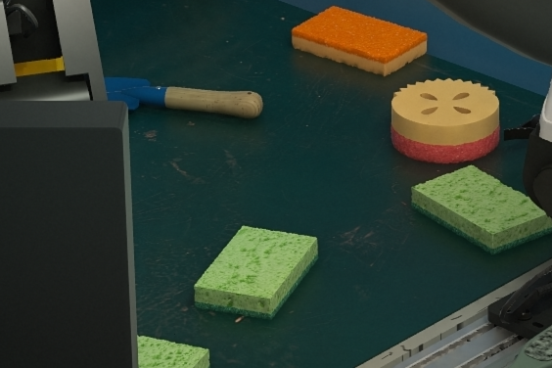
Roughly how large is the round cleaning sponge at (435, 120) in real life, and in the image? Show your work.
Real size ≈ 9.8 cm
Edge pixels: (391, 120), (499, 120)
Apparent size = 499 - 391 = 108 px
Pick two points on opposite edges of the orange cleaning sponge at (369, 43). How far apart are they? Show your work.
Real size ≈ 11.9 cm
Edge pixels: (301, 23), (415, 57)
Apparent size = √((415 - 301)² + (57 - 23)²) = 119 px
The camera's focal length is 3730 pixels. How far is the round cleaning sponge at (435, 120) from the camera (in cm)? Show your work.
Distance = focal length × real size / apparent size = 3730 × 9.8 / 108 = 338.5 cm
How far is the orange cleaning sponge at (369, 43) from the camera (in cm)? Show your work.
Distance = focal length × real size / apparent size = 3730 × 11.9 / 119 = 373.0 cm
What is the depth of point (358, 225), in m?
3.273
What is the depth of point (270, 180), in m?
3.355
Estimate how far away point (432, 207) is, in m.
3.277
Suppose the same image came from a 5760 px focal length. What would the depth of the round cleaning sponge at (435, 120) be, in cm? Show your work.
Distance = focal length × real size / apparent size = 5760 × 9.8 / 108 = 522.7 cm
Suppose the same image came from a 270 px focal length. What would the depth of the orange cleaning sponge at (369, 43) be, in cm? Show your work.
Distance = focal length × real size / apparent size = 270 × 11.9 / 119 = 27.0 cm
